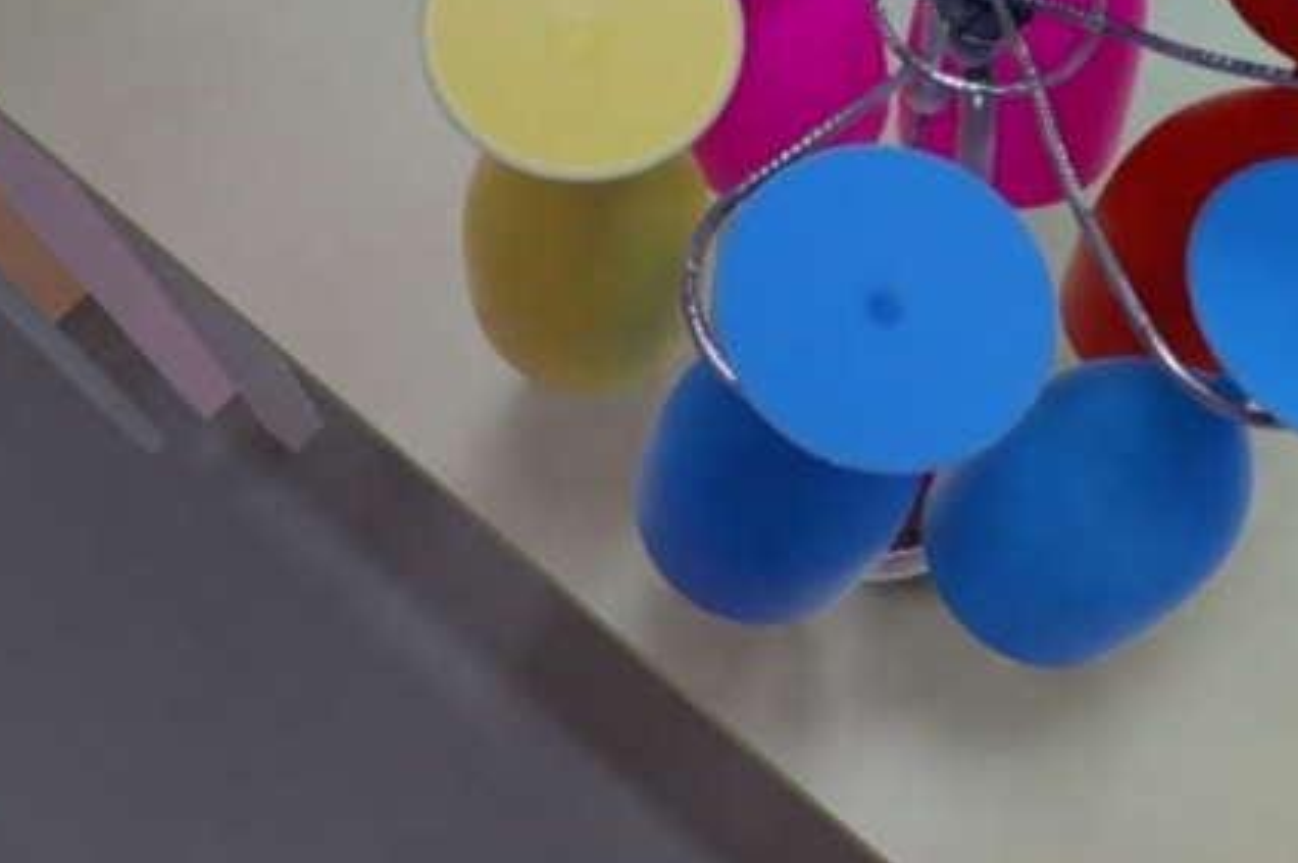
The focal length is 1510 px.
Can you estimate how wide the blue wine glass at <910, 328> actually is? 6.2 cm
Please compare the blue wine glass at <910, 328> and the silver metal wine glass rack at <926, 87> and say which is nearer to the camera. the blue wine glass
